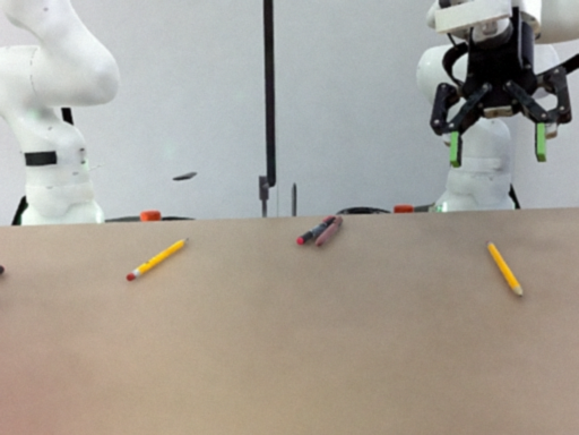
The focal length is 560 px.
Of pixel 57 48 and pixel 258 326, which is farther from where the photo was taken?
pixel 57 48

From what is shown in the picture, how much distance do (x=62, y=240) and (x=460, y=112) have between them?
51.6 centimetres

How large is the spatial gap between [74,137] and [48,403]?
791 mm

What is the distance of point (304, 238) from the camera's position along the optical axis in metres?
0.67

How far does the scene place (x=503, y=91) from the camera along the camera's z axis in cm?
64.5

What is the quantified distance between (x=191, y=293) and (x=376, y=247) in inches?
9.55

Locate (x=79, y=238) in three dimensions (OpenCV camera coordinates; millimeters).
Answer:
(-272, 27, 728)

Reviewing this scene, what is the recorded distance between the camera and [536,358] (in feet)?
1.20

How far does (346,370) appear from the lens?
35.4 cm

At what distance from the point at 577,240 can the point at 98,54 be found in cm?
80.0

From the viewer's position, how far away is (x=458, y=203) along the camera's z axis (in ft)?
3.62

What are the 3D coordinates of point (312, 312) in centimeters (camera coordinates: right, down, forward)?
(1.9, 7.6, 45.5)

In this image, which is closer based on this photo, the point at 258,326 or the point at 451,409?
the point at 451,409

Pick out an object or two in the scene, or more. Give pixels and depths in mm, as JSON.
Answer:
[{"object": "black marker pen", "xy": [320, 227], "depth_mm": 724}, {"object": "yellow pencil", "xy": [500, 264], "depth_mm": 557}]

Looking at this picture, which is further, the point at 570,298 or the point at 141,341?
the point at 570,298

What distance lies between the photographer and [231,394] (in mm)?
327

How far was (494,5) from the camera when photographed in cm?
57.1

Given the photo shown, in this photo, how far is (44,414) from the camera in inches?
12.23
